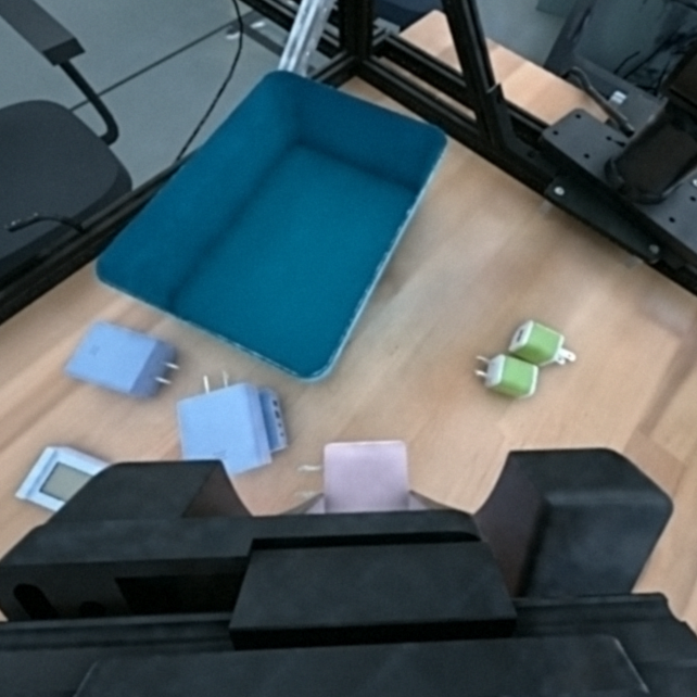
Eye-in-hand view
Q: If I drew a straight line from the teal bin at pixel [271, 263] to point [418, 208], how long would it be?
A: ~166 millimetres
Q: If you measured straight from the green charger at pixel [539, 342] to the light blue charger at pixel [101, 351] with a ruler, what would you get?
A: ~350 millimetres
Q: Please report the distance between the lens and the green charger at pixel [539, 342].
A: ~237 millimetres
Q: Estimate depth: the teal bin at pixel [271, 263].
A: ~293 millimetres
Q: Compare the light blue charger at pixel [101, 351] with point [418, 208]: which one is closer to the camera?
A: the light blue charger at pixel [101, 351]
Q: Can you tell how far point [392, 261] is from the camera?
A: ~292 millimetres
